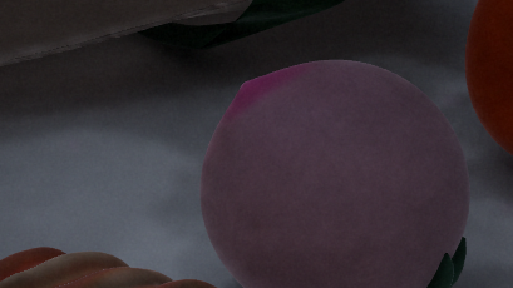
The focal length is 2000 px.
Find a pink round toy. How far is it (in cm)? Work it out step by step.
Position in the image: (369, 174)
Edge pixels: (199, 191), (470, 191)
Apparent size = 470 − 199 = 271 px
Physical size ≈ 6.5 cm
Distance = focal length × physical size / apparent size = 2000 × 6.5 / 271 = 48.0 cm
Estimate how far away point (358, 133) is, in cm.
46.4
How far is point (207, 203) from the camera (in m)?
0.483
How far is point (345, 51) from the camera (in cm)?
69.1
